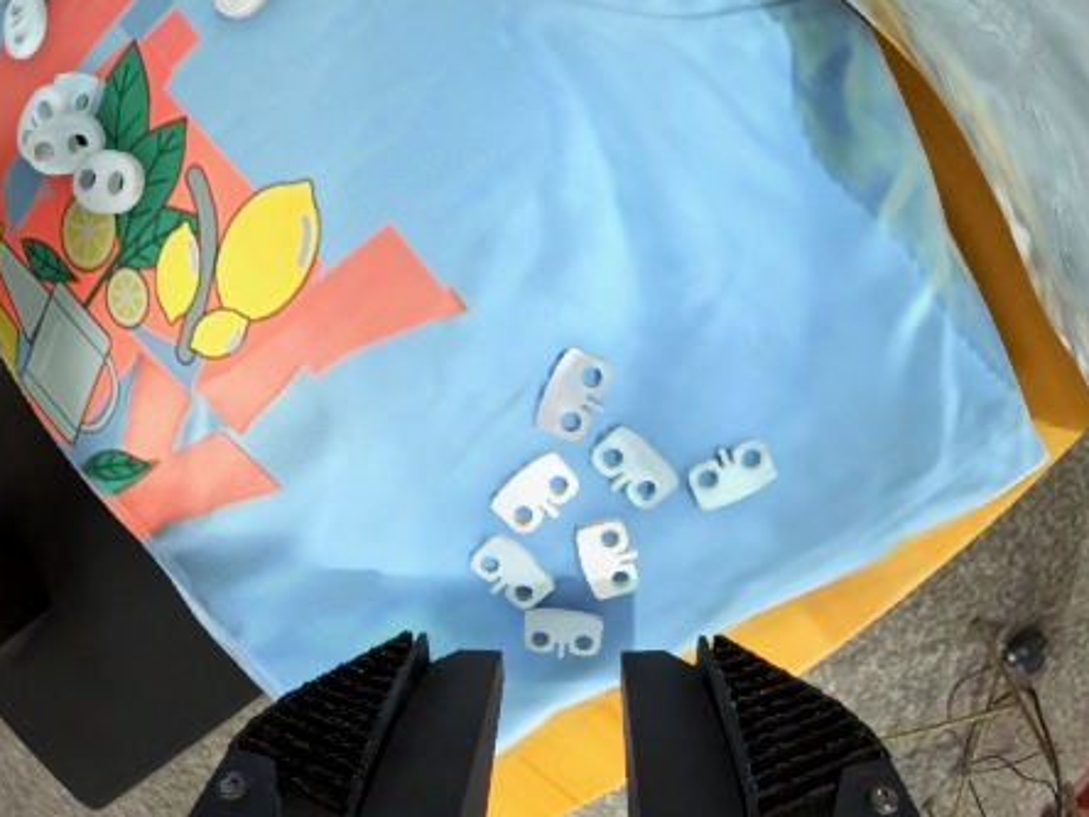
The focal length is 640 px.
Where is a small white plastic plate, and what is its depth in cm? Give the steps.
Location: (732, 487)
Opposite edges: (694, 489), (767, 453)
Span in the image = sqrt((767 - 694)**2 + (489 - 453)**2) = 81 px
Actual span ~ 1.7 cm
Depth = focal length * actual span / span in the image = 640 * 1.7 / 81 = 13.4 cm
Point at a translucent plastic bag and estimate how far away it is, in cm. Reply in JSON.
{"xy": [1016, 55], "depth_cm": 7.5}
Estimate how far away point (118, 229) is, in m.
0.12
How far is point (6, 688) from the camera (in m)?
0.51
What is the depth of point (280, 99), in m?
0.12
